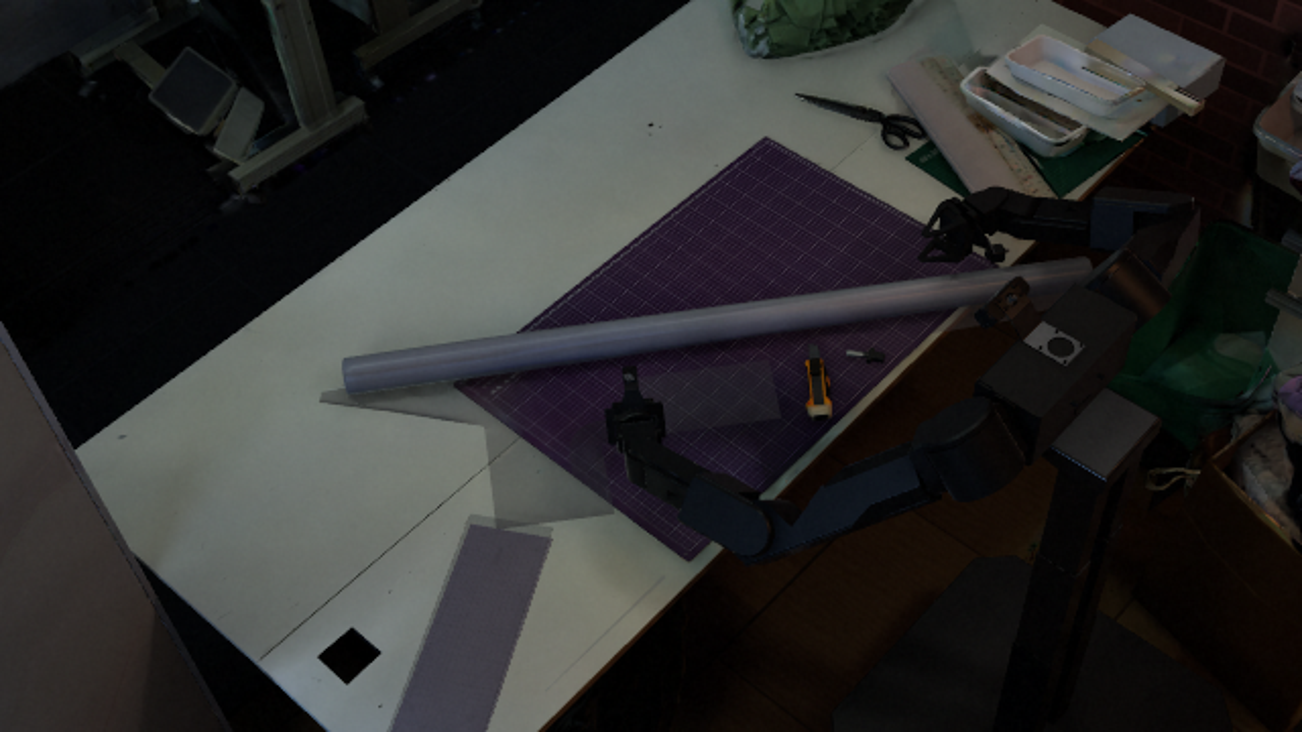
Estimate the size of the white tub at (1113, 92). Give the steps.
Real size ~ 26.0 cm
Opposite edges: (1013, 49), (1129, 103)
Size in the image = sqrt((1129 - 1013)**2 + (103 - 49)**2) = 128 px
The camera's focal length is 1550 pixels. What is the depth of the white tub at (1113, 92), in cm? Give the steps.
Depth = focal length * real size / size in the image = 1550 * 26.0 / 128 = 314.8 cm
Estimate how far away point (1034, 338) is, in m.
2.307
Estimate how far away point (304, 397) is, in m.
2.903
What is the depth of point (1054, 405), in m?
2.234
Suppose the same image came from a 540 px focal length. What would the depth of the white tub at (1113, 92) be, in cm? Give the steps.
Depth = focal length * real size / size in the image = 540 * 26.0 / 128 = 109.7 cm
